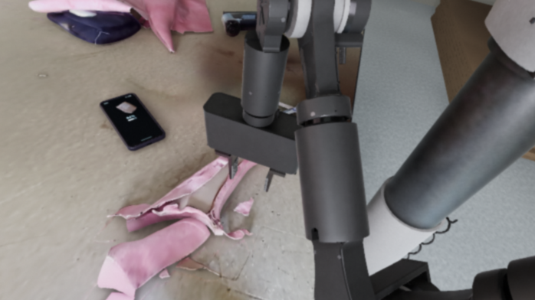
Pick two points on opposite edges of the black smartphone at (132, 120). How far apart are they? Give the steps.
Actual size ≈ 8.8 cm
Opposite edges: (116, 131), (148, 110)
Size in pixels = √((148 − 116)² + (131 − 110)²) = 38 px
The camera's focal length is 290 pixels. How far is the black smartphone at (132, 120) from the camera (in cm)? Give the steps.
Depth = focal length × actual size ÷ size in pixels = 290 × 8.8 ÷ 38 = 67.2 cm
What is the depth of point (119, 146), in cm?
60.3
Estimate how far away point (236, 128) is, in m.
0.38
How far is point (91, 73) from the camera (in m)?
0.74
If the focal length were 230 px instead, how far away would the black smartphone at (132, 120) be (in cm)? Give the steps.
Depth = focal length × actual size ÷ size in pixels = 230 × 8.8 ÷ 38 = 53.3 cm
